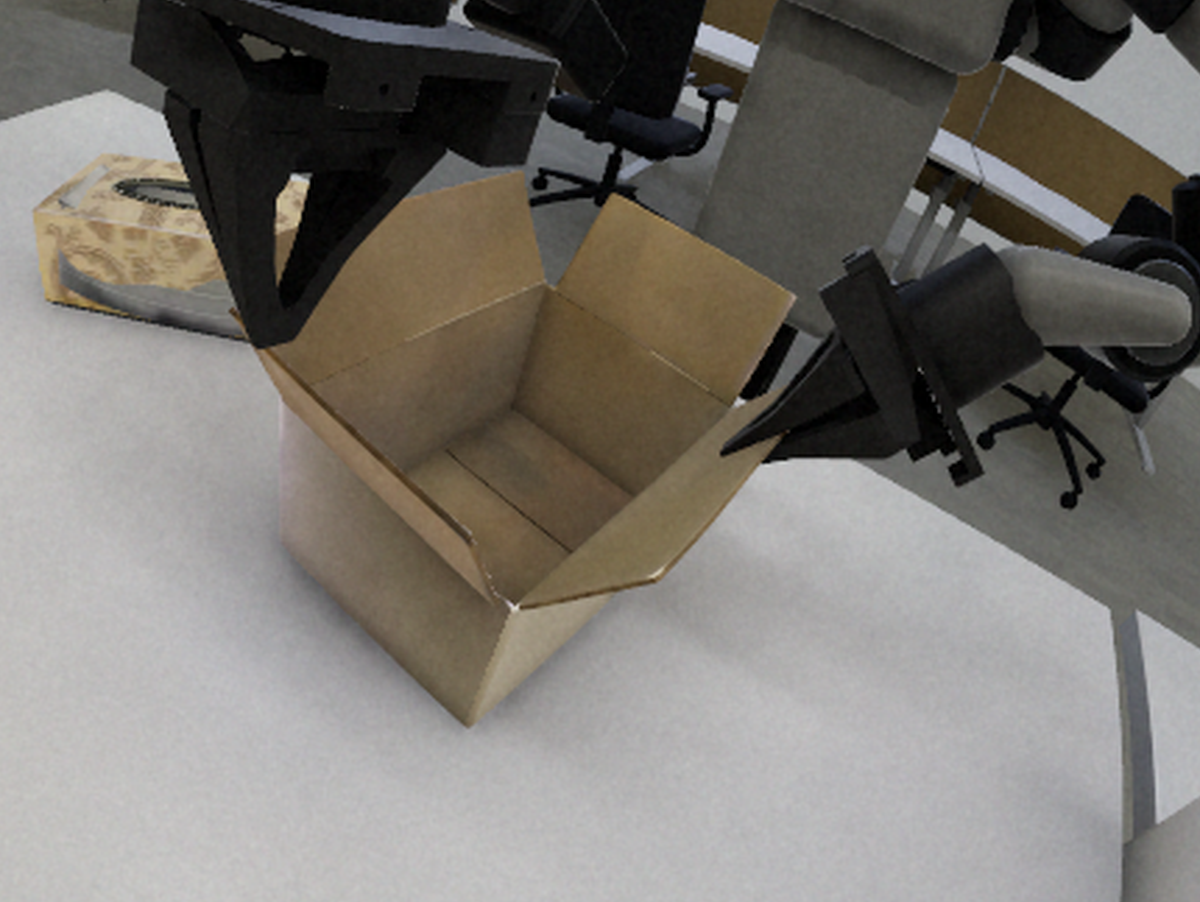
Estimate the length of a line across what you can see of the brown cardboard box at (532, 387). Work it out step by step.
Real size ≈ 29.9 cm
Endpoints: (329, 595), (686, 231)
Apparent size = √((686 - 329)² + (595 - 231)²) = 510 px
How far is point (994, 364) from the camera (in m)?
0.248
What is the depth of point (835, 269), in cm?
60.8
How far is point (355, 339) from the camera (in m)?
0.371
